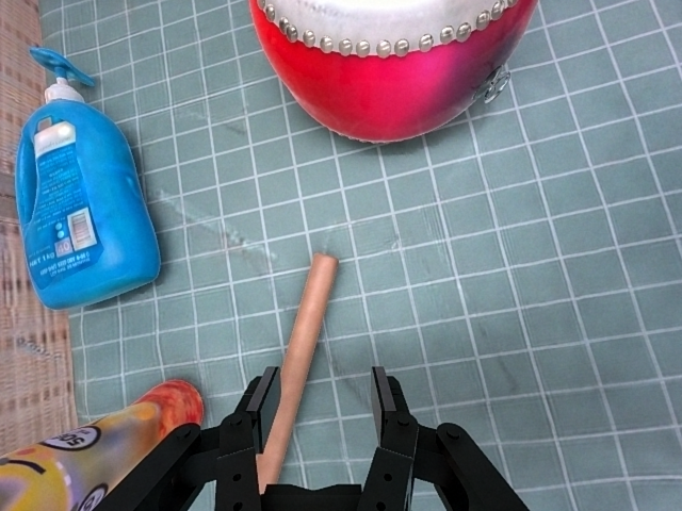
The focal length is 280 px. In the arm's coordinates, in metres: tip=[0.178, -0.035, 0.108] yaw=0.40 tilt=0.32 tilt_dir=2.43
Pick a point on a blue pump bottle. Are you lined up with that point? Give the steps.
Blue pump bottle: at (94, 188)
Where the gripper would land: (350, 339)
Error right in the image ≈ -0.252 m
Error up in the image ≈ 0.153 m
Image right, in the arm's axes = (cos(yaw), sin(yaw)) = (cos(0.40), sin(0.40)) = (0.921, 0.389)
Image up, in the arm's axes = (-sin(yaw), cos(yaw)) = (-0.389, 0.921)
Move = error right × image right + error up × image up = -0.252 × (0.921, 0.389) + 0.153 × (-0.389, 0.921) = (-0.292, 0.043) m
New position = tip + move = (0.178, -0.035) + (-0.292, 0.043) = (-0.114, 0.008) m
Length of the move = √((-0.292)² + 0.043²) = 0.295 m
Lined up (within 0.02 m)? 0.295 ≥ 0.02, so no
